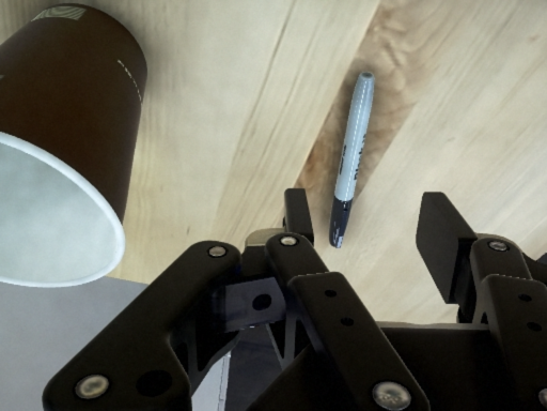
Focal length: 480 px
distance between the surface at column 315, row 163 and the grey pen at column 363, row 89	2.5 inches
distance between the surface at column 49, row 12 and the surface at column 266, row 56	4.0 inches
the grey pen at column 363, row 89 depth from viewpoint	9.5 inches
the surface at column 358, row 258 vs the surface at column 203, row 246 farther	the surface at column 358, row 258
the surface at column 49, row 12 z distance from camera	8.5 inches
